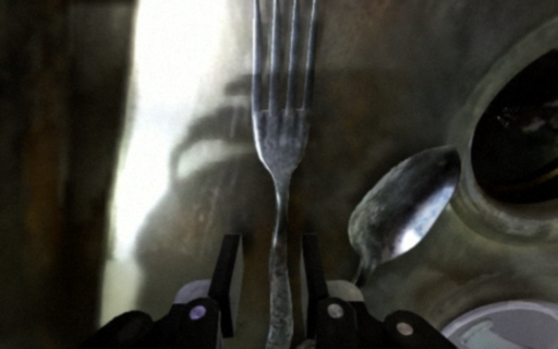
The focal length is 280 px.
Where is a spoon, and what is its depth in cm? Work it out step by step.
Position in the image: (403, 193)
Edges: (357, 253), (458, 152)
Size in pixels = √((458 − 357)² + (253 − 152)²) = 143 px
True size ≈ 5.9 cm
Depth = focal length × true size ÷ size in pixels = 280 × 5.9 ÷ 143 = 11.6 cm
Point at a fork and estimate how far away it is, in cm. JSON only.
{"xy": [280, 144], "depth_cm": 11.1}
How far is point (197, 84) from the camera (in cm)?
10.5
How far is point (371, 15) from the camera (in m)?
0.097
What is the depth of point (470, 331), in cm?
13.9
